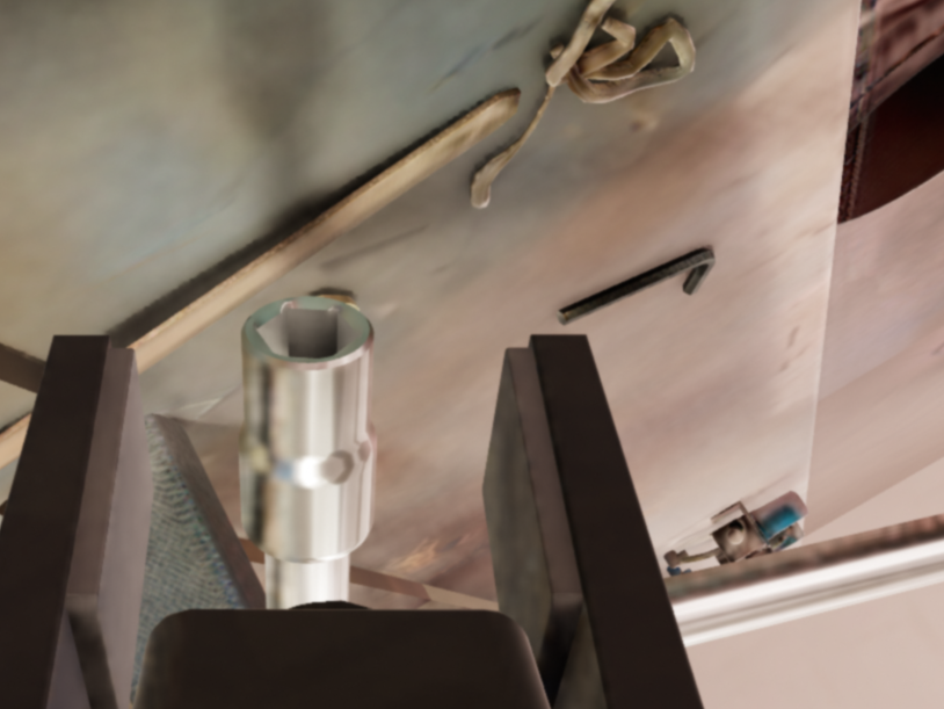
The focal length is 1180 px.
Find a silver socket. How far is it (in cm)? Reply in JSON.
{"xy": [302, 474], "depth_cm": 17.7}
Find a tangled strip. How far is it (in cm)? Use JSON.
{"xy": [568, 57], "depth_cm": 30.2}
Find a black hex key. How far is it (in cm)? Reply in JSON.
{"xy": [645, 281], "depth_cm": 48.4}
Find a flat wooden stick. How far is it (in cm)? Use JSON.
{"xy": [485, 116], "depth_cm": 31.7}
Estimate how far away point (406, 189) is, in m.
0.325
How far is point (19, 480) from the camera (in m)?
0.122
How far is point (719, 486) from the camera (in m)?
1.040
